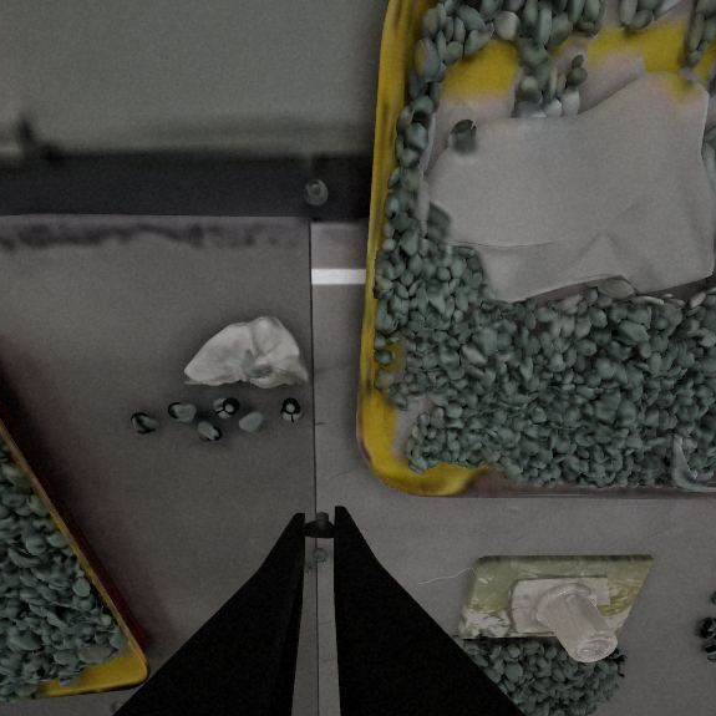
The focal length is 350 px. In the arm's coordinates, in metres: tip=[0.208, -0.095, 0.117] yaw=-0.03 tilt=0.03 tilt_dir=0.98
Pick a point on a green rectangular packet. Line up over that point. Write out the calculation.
Green rectangular packet: at (487, 602)
Spot straight below the gripper: (320, 427)
Gap right in the image ≈ 0.107 m
Gap up in the image ≈ -0.119 m
Image right, in the arm's axes = (cos(yaw), sin(yaw)) = (cos(-0.03), sin(-0.03)) = (1.000, -0.030)
Image up, in the arm's axes = (-sin(yaw), cos(yaw)) = (0.030, 1.000)
Move = gap right * image right + gap up * image up = 0.107 * (1.000, -0.030) + (-0.119) * (0.030, 1.000) = (0.103, -0.122) m
Goal = tip + move = (0.208, -0.095) + (0.103, -0.122) = (0.311, -0.217) m
Distance to move = sqrt(0.103^2 + (-0.122)^2) = 0.160 m
Lined up already (within 0.02 m)? 0.160 >= 0.02, so no
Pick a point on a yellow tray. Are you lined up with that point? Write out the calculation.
Yellow tray: at (379, 417)
Spot straight below the gripper: (320, 427)
Gap right in the image ≈ 0.028 m
Gap up in the image ≈ 0.008 m
Image right, in the arm's axes = (cos(yaw), sin(yaw)) = (cos(-0.03), sin(-0.03)) = (1.000, -0.030)
Image up, in the arm's axes = (-sin(yaw), cos(yaw)) = (0.030, 1.000)
Move = gap right * image right + gap up * image up = 0.028 * (1.000, -0.030) + 0.008 * (0.030, 1.000) = (0.028, 0.007) m
Goal = tip + move = (0.208, -0.095) + (0.028, 0.007) = (0.236, -0.088) m
Distance to move = sqrt(0.028^2 + 0.007^2) = 0.029 m
Lined up (within 0.02 m)? 0.029 >= 0.02, so no
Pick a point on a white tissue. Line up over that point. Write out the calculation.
White tissue: at (575, 179)
Spot straight below the gripper: (320, 427)
Gap right in the image ≈ 0.086 m
Gap up in the image ≈ 0.105 m
Image right, in the arm's axes = (cos(yaw), sin(yaw)) = (cos(-0.03), sin(-0.03)) = (1.000, -0.030)
Image up, in the arm's axes = (-sin(yaw), cos(yaw)) = (0.030, 1.000)
Move = gap right * image right + gap up * image up = 0.086 * (1.000, -0.030) + 0.105 * (0.030, 1.000) = (0.089, 0.102) m
Goal = tip + move = (0.208, -0.095) + (0.089, 0.102) = (0.297, 0.007) m
Distance to move = sqrt(0.089^2 + 0.102^2) = 0.135 m
Lined up already (within 0.02 m)? 0.135 >= 0.02, so no
